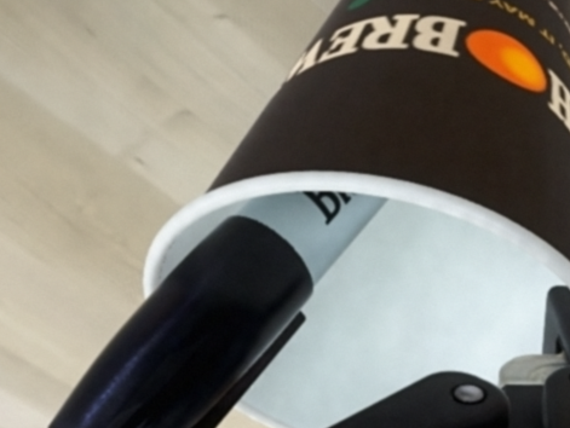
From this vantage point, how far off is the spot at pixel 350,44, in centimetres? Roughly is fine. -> Close to 16 cm.
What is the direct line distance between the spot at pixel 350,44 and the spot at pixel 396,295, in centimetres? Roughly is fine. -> 7 cm
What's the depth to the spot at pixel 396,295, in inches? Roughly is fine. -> Around 8 in.
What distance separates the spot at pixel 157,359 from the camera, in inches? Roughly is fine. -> Looks like 5 in.
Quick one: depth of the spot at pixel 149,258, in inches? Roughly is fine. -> About 6 in from the camera.
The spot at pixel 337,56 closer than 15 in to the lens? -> Yes.
